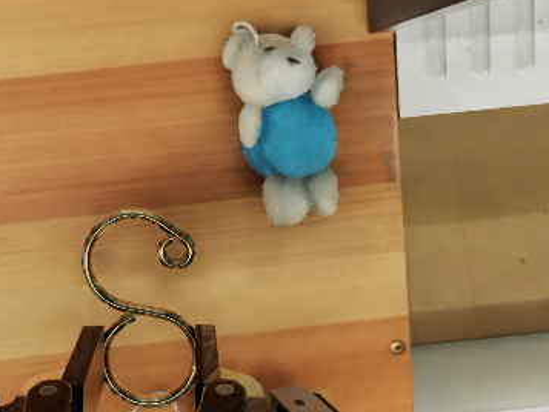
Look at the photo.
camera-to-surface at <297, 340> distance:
243 mm
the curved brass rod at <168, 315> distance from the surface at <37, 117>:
95 mm
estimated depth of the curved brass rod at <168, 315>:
183 mm
